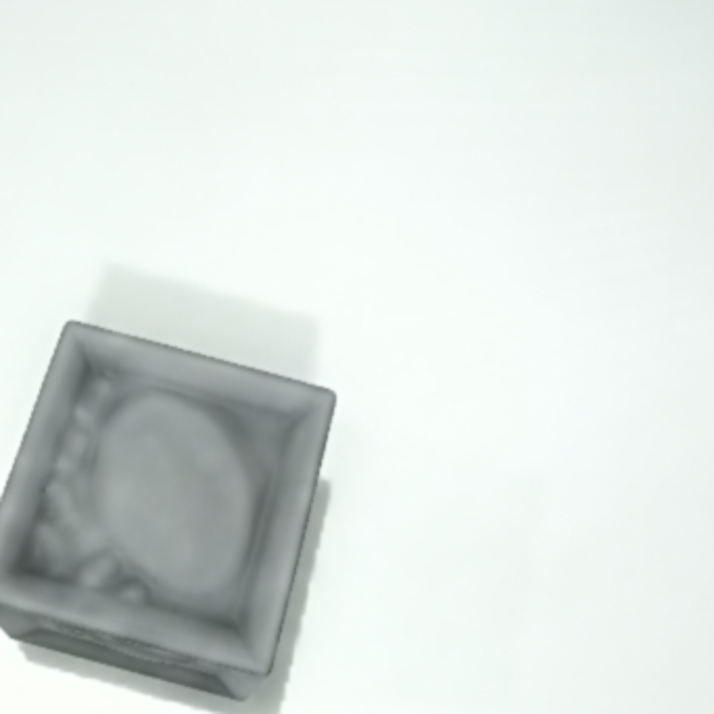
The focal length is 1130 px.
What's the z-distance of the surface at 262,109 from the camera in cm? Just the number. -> 30.1
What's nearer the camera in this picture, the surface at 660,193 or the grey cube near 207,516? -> grey cube near 207,516
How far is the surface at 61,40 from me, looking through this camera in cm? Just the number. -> 29.9
